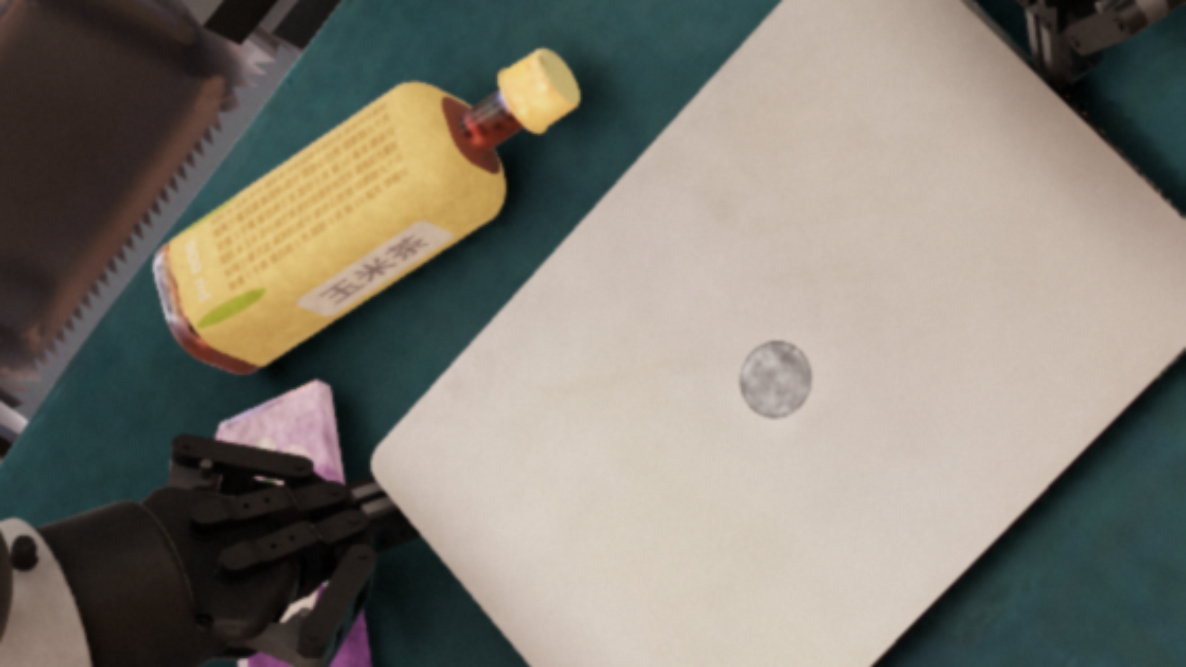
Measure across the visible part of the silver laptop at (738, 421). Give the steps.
Real size ≈ 30.4 cm
Endpoints: (516, 647), (1063, 93)
Size in the image = sqrt((1063 - 516)^2 + (647 - 93)^2) = 779 px
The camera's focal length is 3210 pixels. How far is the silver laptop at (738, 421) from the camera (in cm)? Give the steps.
Distance = focal length * real size / size in the image = 3210 * 30.4 / 779 = 125.3 cm
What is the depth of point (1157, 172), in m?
1.20
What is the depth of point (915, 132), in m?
1.22
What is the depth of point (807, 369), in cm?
122.3
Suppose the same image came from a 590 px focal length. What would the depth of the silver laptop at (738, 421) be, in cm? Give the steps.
Distance = focal length * real size / size in the image = 590 * 30.4 / 779 = 23.0 cm
